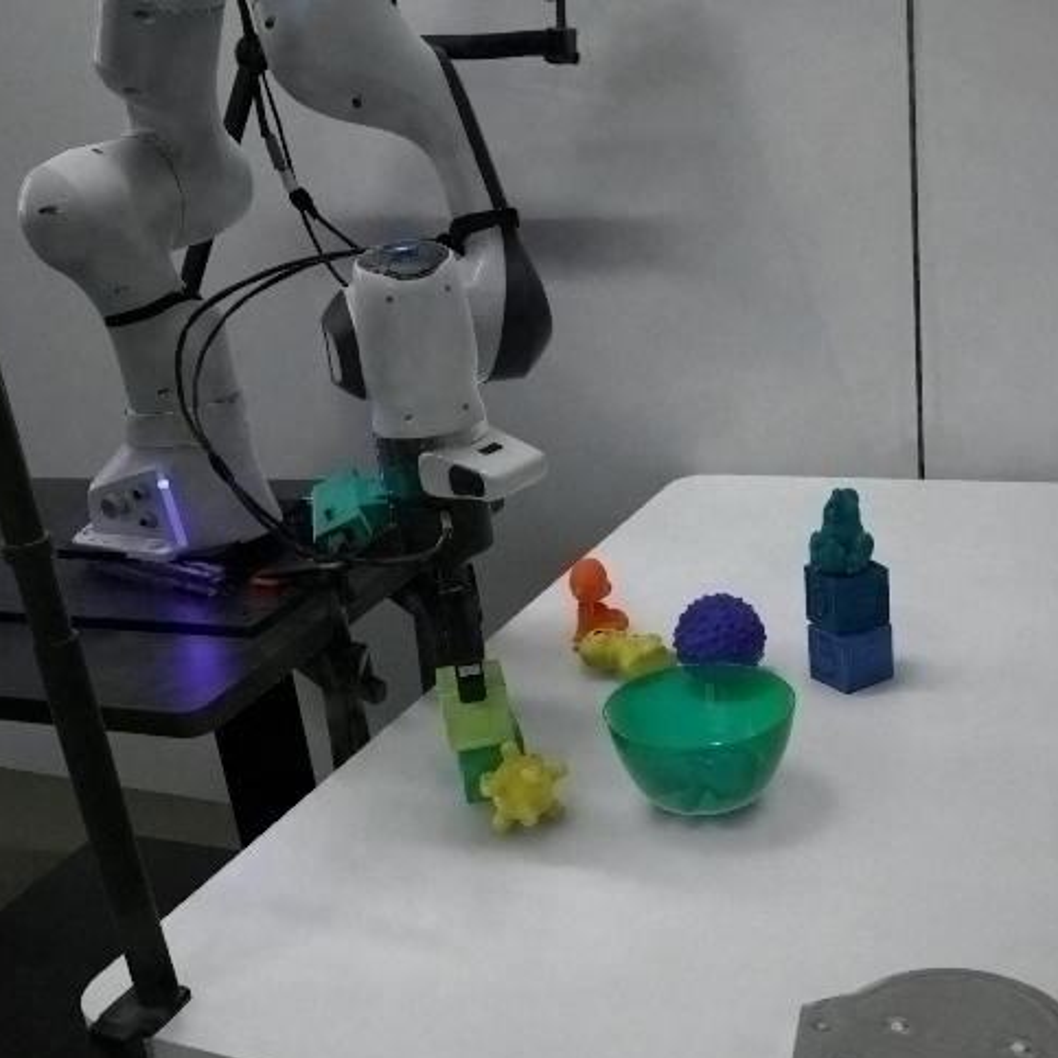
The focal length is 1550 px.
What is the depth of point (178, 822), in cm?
271.1
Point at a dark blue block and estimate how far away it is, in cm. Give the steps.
Pixel: (853, 612)
Endpoints: (806, 601), (889, 595)
Size in the image = sqrt((889 - 806)**2 + (601 - 595)**2) = 83 px
Physical size ~ 7.3 cm
Distance from the camera = focal length * physical size / size in the image = 1550 * 7.3 / 83 = 136.3 cm
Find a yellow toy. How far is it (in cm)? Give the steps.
Pixel: (524, 778)
Endpoints: (482, 782), (553, 790)
Size in the image = sqrt((553 - 482)**2 + (790 - 782)**2) = 71 px
Physical size ~ 5.9 cm
Distance from the camera = focal length * physical size / size in the image = 1550 * 5.9 / 71 = 128.8 cm
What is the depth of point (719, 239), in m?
1.872
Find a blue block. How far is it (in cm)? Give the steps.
Pixel: (826, 656)
Endpoints: (808, 659), (893, 659)
Size in the image = 893 - 808 = 85 px
Physical size ~ 7.5 cm
Distance from the camera = focal length * physical size / size in the image = 1550 * 7.5 / 85 = 136.8 cm
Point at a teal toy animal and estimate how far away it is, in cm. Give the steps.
Pixel: (835, 553)
Endpoints: (841, 489), (841, 571)
Size in the image = 571 - 489 = 82 px
Physical size ~ 7.1 cm
Distance from the camera = focal length * physical size / size in the image = 1550 * 7.1 / 82 = 134.2 cm
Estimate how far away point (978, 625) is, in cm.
147.9
